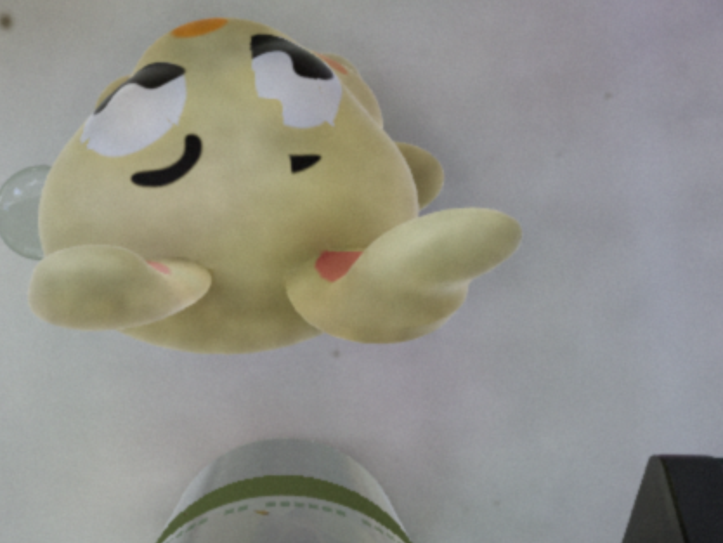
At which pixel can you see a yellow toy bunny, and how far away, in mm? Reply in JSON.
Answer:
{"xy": [248, 172], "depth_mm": 173}

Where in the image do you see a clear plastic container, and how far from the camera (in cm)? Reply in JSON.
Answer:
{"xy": [330, 533], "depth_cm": 22.0}

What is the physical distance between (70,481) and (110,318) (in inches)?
6.07

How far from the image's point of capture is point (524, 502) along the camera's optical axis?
29.5 cm

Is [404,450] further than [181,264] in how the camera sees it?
Yes

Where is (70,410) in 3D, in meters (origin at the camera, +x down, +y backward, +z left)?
(0.032, -0.284, 0.067)

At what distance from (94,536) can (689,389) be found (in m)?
0.143

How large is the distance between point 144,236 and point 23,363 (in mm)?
118

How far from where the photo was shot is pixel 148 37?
26.5 cm

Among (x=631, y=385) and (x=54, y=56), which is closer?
(x=54, y=56)

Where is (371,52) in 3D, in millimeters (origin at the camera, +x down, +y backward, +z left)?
(-47, -268, -2)

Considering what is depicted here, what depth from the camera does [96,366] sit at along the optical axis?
0.924ft

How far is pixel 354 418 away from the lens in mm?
288

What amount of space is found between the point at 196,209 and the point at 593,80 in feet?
0.419

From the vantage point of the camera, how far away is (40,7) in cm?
26.2

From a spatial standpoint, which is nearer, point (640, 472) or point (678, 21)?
point (678, 21)

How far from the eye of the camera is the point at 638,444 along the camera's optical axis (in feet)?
0.961

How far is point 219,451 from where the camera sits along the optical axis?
288 millimetres

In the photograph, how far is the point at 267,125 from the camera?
0.578 ft
